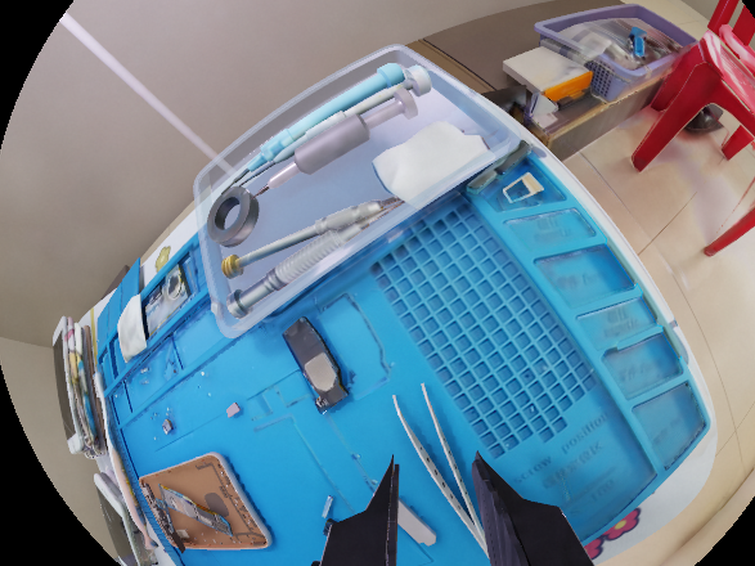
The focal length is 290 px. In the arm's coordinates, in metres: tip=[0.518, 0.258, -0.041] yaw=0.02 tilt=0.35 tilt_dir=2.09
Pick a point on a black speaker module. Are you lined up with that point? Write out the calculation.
Black speaker module: pixel (300, 344)
Where the gripper would land: (444, 419)
Gap right in the image: about -0.073 m
Gap up in the image: about 0.036 m
Image right, in the arm's axes = (cos(yaw), sin(yaw)) = (cos(0.02), sin(0.02)) = (1.000, 0.020)
Image up, in the arm's axes = (-sin(yaw), cos(yaw)) = (-0.020, 1.000)
Move = gap right * image right + gap up * image up = -0.073 * (1.000, 0.020) + 0.036 * (-0.020, 1.000) = (-0.074, 0.035) m
New position = tip + move = (0.518, 0.258) + (-0.074, 0.035) = (0.444, 0.293) m
Distance to move = sqrt((-0.074)^2 + 0.035^2) = 0.082 m
Lined up (within 0.02 m)? 0.082 >= 0.02, so no
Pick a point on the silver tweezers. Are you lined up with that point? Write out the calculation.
Silver tweezers: pixel (430, 466)
Where the gripper would land: (444, 419)
Gap right in the image: about -0.005 m
Gap up in the image: about -0.021 m
Image right, in the arm's axes = (cos(yaw), sin(yaw)) = (cos(0.02), sin(0.02)) = (1.000, 0.020)
Image up, in the arm's axes = (-sin(yaw), cos(yaw)) = (-0.020, 1.000)
Move = gap right * image right + gap up * image up = -0.005 * (1.000, 0.020) + (-0.021) * (-0.020, 1.000) = (-0.005, -0.021) m
New position = tip + move = (0.518, 0.258) + (-0.005, -0.021) = (0.513, 0.237) m
Distance to move = sqrt((-0.005)^2 + (-0.021)^2) = 0.022 m
Lined up (within 0.02 m)? 0.022 >= 0.02, so no
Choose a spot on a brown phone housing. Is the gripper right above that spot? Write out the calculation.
Brown phone housing: pixel (227, 497)
Where the gripper would land: (444, 419)
Gap right in the image: about -0.140 m
Gap up in the image: about -0.080 m
Image right, in the arm's axes = (cos(yaw), sin(yaw)) = (cos(0.02), sin(0.02)) = (1.000, 0.020)
Image up, in the arm's axes = (-sin(yaw), cos(yaw)) = (-0.020, 1.000)
Move = gap right * image right + gap up * image up = -0.140 * (1.000, 0.020) + (-0.080) * (-0.020, 1.000) = (-0.138, -0.083) m
New position = tip + move = (0.518, 0.258) + (-0.138, -0.083) = (0.380, 0.175) m
Distance to move = sqrt((-0.138)^2 + (-0.083)^2) = 0.161 m
Lined up (within 0.02 m)? 0.161 >= 0.02, so no
